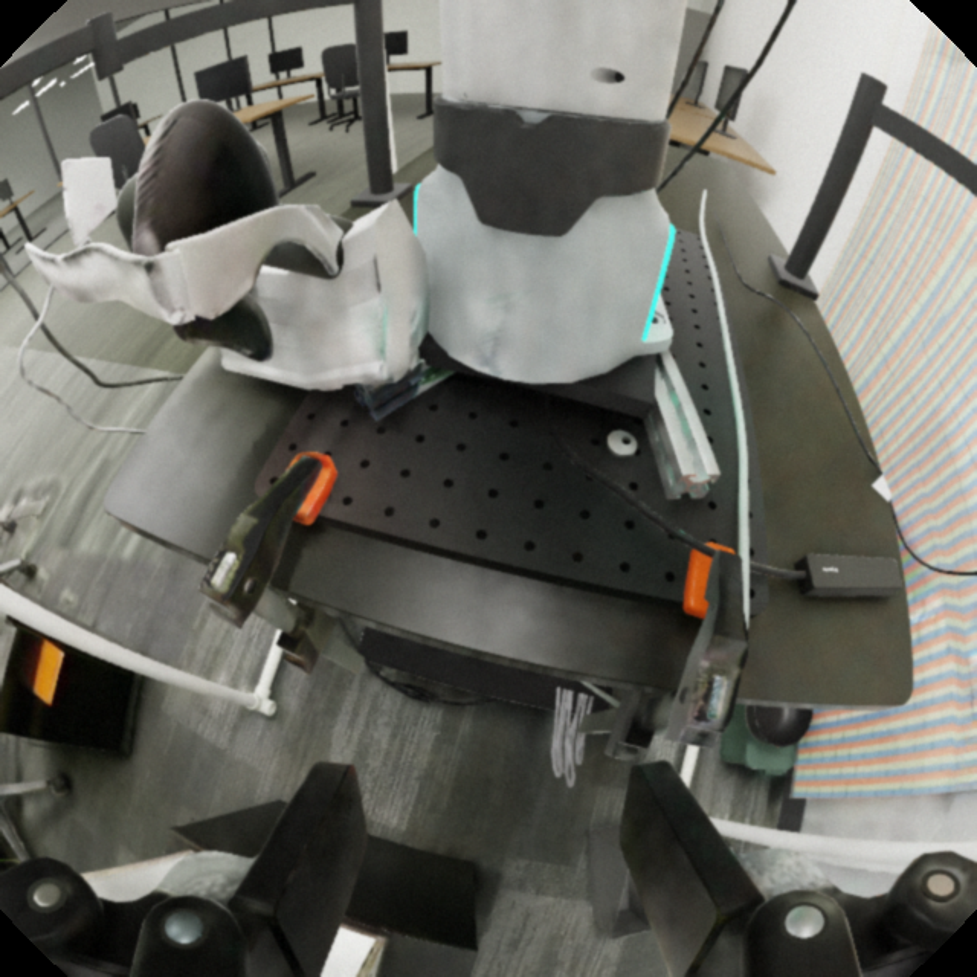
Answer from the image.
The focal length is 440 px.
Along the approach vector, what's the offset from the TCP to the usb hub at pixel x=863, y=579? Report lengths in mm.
140 mm along the approach axis.
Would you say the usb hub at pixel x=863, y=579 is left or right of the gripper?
Right, as far as I can tell.
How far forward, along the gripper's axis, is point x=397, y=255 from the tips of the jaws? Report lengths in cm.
Around 11.8 cm to go.
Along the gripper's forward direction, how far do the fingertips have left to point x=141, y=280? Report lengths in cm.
About 3.3 cm, forward only.
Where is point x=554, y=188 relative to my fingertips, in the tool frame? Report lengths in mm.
Shift 27 mm to the right, 182 mm up and 85 mm forward.
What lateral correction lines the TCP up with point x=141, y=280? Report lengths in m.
Maybe 0.113 m to the left.
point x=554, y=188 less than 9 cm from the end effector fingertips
no
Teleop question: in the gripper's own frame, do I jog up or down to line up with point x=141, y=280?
For pointing at point x=141, y=280, the required vertical shift in the tool frame is up.
